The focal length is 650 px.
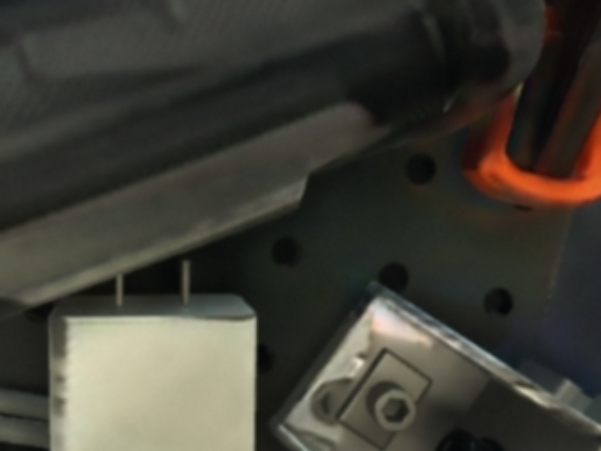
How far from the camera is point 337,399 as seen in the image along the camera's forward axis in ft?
0.468

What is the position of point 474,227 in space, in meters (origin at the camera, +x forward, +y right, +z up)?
(0.155, 0.037, 0.000)

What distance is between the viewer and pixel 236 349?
0.116 m

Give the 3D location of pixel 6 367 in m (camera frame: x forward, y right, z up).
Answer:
(0.133, -0.065, -0.031)

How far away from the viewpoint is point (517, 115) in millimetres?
146

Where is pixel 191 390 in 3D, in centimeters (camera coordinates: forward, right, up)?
(11.4, -2.0, -2.9)

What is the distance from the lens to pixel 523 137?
0.144 meters

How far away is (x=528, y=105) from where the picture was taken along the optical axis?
0.144 meters

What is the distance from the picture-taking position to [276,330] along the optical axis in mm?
147

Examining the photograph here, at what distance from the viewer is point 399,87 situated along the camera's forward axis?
0.108 meters

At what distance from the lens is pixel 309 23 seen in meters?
0.100

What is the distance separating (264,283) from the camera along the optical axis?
5.72 inches
